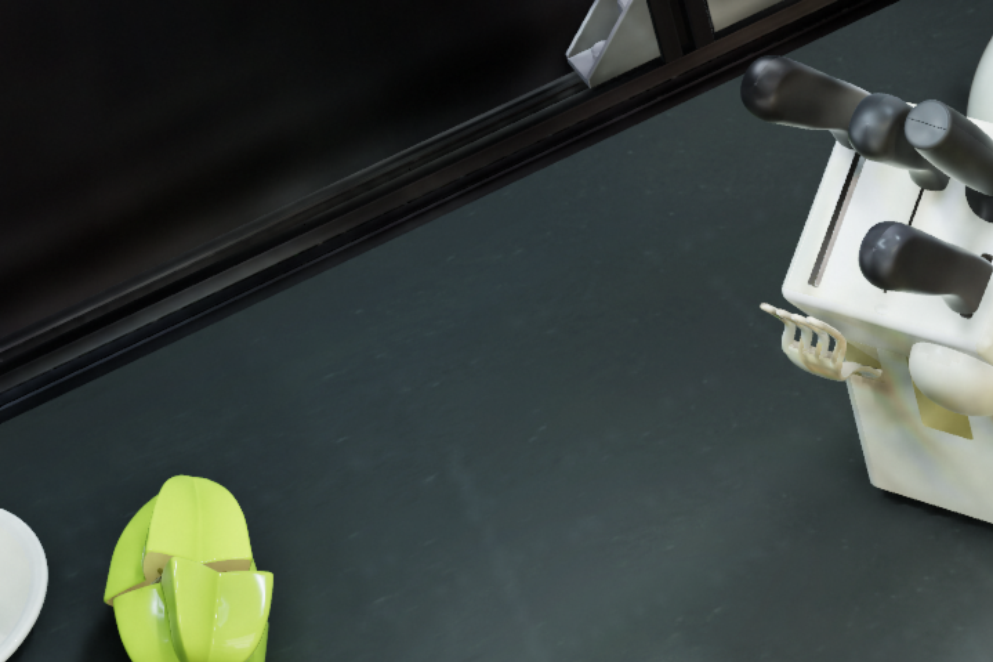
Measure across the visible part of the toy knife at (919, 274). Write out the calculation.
Actual size ≈ 1.7 cm
Edge pixels: (912, 294), (934, 237)
Size in the image = √((934 - 912)² + (294 - 237)²) = 61 px
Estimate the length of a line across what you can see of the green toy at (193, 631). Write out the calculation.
Actual size ≈ 4.8 cm
Edge pixels: (117, 624), (266, 639)
Size in the image = √((266 - 117)² + (639 - 624)²) = 150 px
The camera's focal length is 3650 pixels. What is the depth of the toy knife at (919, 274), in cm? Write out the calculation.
Depth = focal length · actual size / size in the image = 3650 · 1.7 / 61 = 101.7 cm
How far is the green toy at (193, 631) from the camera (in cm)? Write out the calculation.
Depth = focal length · actual size / size in the image = 3650 · 4.8 / 150 = 116.8 cm
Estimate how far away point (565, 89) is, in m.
1.294
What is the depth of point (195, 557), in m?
1.121
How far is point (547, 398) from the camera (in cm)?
120.1
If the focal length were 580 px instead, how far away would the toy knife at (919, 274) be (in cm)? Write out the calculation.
Depth = focal length · actual size / size in the image = 580 · 1.7 / 61 = 16.2 cm
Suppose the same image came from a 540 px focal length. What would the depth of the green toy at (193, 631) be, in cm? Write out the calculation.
Depth = focal length · actual size / size in the image = 540 · 4.8 / 150 = 17.3 cm
